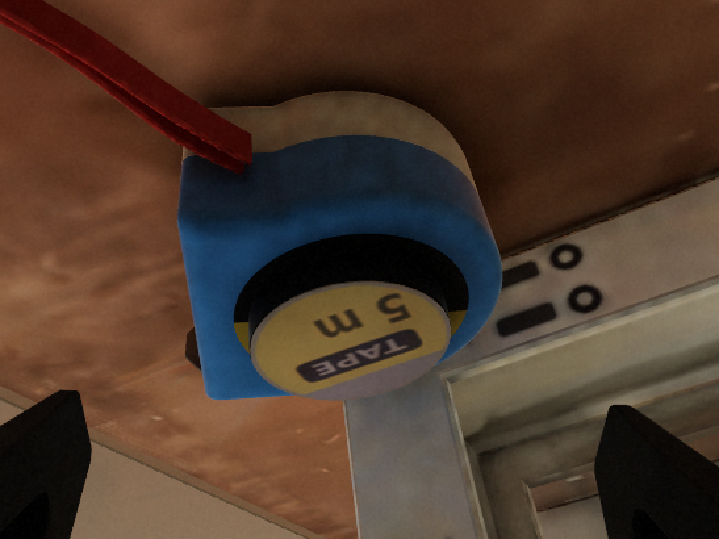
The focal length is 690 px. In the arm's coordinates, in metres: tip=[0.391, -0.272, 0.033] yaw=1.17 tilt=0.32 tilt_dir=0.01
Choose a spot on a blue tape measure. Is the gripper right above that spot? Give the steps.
Blue tape measure: pixel (370, 262)
Going straight down, the gripper lands at: (332, 326)
Offset right in the image ≈ 0.007 m
Offset up in the image ≈ 0.012 m
Image right, in the arm's axes = (cos(yaw), sin(yaw)) = (cos(1.17), sin(1.17)) = (0.390, 0.921)
Image up, in the arm's axes = (-sin(yaw), cos(yaw)) = (-0.921, 0.390)
Move = offset right * image right + offset up * image up = 0.007 * (0.390, 0.921) + 0.012 * (-0.921, 0.390) = (-0.008, 0.011) m
Target = tip + move = (0.391, -0.272) + (-0.008, 0.011) = (0.383, -0.261) m
Length of the move = sqrt((-0.008)^2 + 0.011^2) = 0.014 m
Lined up (within 0.02 m)? 0.014 < 0.02, so yes
